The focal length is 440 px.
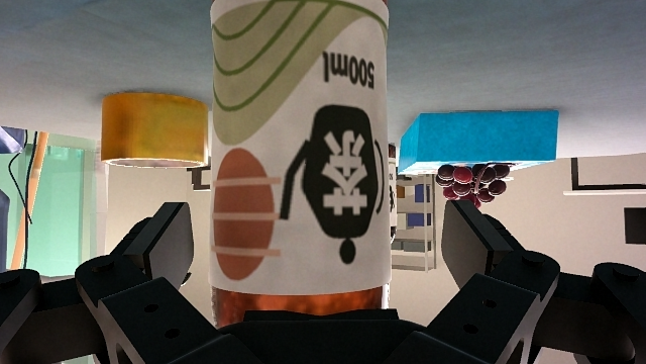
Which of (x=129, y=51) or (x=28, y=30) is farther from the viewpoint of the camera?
(x=129, y=51)

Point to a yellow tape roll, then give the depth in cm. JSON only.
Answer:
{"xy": [124, 127], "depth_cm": 36.0}

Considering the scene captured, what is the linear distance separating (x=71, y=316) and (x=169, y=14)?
0.164 m

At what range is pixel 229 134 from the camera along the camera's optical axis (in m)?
0.146

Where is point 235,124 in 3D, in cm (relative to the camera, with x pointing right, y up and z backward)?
(-2.8, 1.9, -14.4)

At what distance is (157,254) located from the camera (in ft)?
0.382

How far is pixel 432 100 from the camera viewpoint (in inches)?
15.57

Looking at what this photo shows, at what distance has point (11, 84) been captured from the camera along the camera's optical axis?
1.102ft

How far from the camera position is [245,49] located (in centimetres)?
14.3

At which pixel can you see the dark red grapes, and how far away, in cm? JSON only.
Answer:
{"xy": [468, 181], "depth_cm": 44.1}

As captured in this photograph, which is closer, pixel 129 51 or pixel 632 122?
pixel 129 51

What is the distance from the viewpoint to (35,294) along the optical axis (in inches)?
3.78

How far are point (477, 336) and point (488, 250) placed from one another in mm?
43

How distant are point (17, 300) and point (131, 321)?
0.032 m

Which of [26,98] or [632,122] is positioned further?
[632,122]

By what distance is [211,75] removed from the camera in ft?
1.037

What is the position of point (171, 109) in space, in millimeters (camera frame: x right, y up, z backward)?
(-126, 60, -367)

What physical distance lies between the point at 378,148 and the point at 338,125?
19 mm

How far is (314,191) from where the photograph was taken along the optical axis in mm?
136
